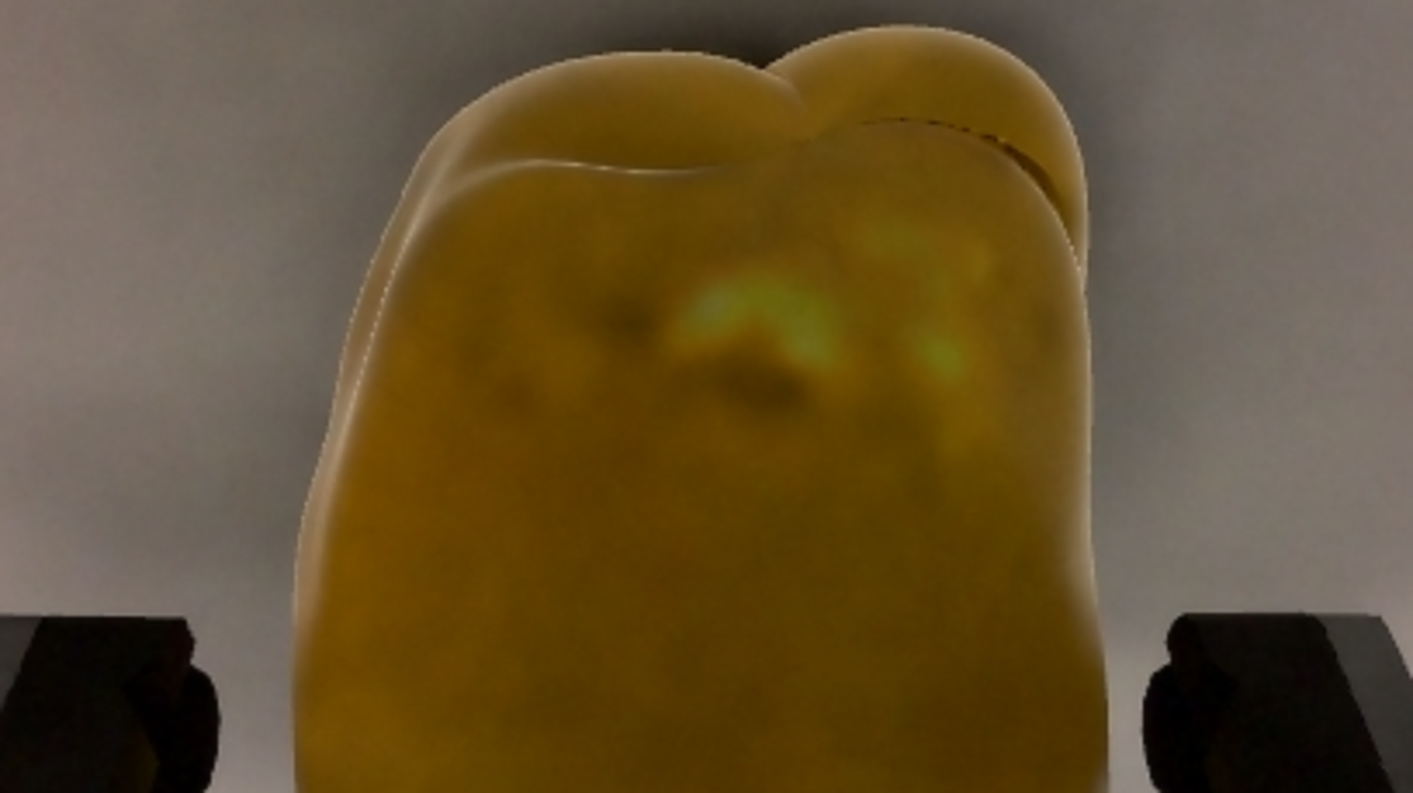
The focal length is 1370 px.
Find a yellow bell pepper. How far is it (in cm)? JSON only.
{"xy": [656, 659], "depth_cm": 8.6}
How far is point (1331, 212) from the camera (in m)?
0.131
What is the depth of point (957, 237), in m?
0.084
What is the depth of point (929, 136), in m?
0.089
